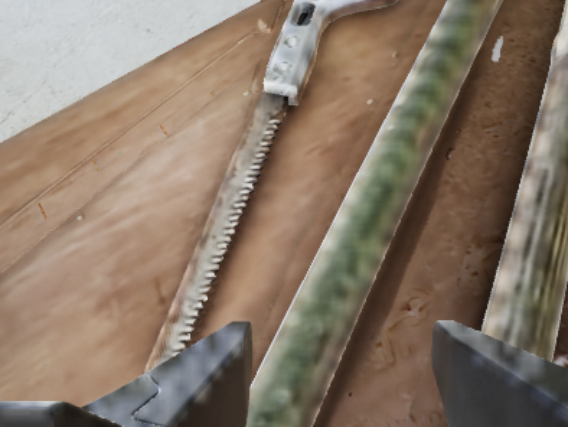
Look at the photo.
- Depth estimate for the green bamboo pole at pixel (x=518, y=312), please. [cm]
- about 20.6 centimetres
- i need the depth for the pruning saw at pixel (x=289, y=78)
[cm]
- about 30.8 centimetres
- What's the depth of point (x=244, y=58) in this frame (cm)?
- about 34.9 centimetres
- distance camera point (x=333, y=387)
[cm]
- about 22.5 centimetres
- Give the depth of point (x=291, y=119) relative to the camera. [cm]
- about 31.4 centimetres
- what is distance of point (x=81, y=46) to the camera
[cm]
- about 169.9 centimetres
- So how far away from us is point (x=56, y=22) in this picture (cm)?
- about 179.6 centimetres
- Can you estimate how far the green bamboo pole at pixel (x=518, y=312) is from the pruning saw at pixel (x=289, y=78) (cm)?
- about 18.4 centimetres
